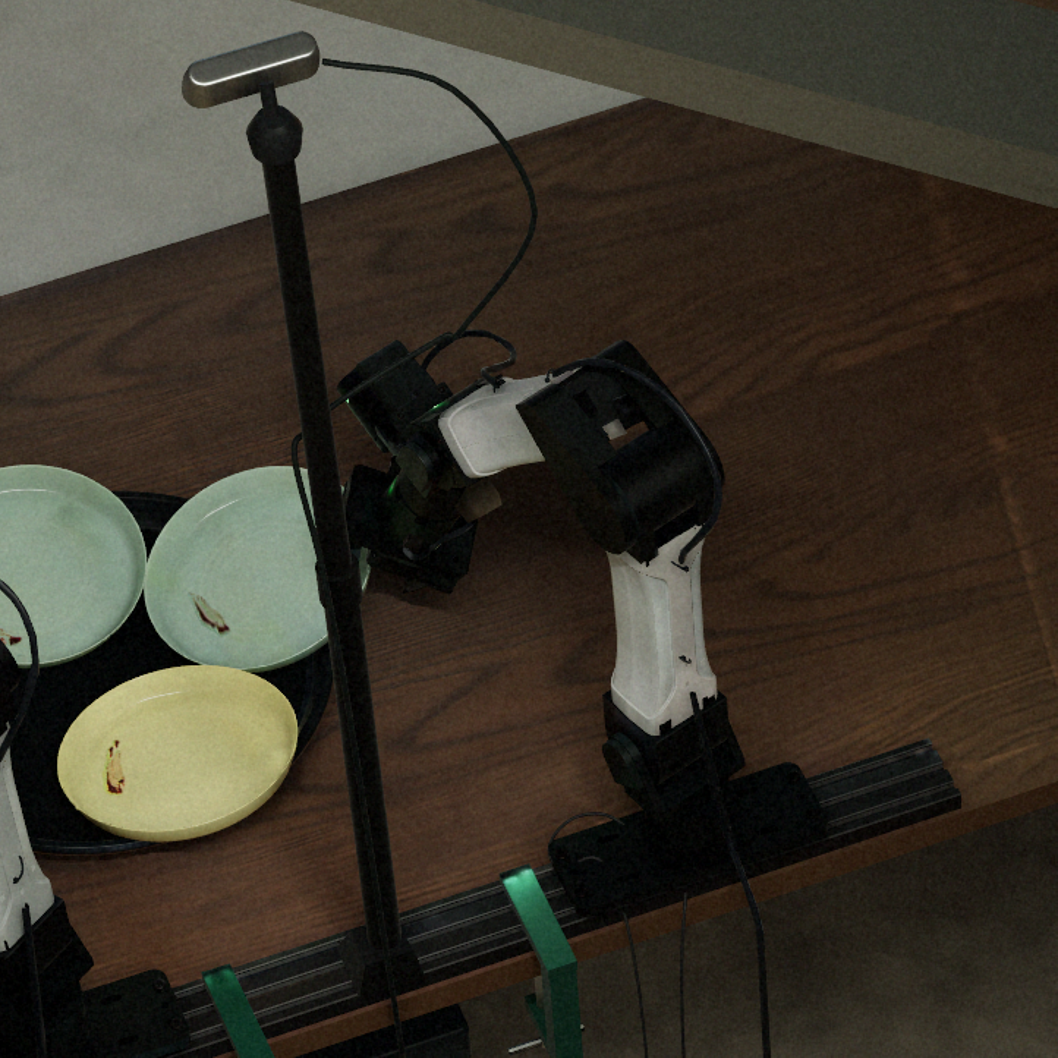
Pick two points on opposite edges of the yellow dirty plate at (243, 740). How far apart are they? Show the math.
Real size ≈ 18.5 cm
Opposite edges: (60, 783), (297, 724)
Size in the image = sqrt((297 - 60)^2 + (783 - 724)^2) = 244 px
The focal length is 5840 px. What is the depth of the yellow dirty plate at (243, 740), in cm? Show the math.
Distance = focal length * real size / size in the image = 5840 * 18.5 / 244 = 442.8 cm
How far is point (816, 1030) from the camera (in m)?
5.150
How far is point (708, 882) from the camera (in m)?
4.318
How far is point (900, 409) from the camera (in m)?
4.636
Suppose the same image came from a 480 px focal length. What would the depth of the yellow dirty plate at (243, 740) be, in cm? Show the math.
Distance = focal length * real size / size in the image = 480 * 18.5 / 244 = 36.4 cm
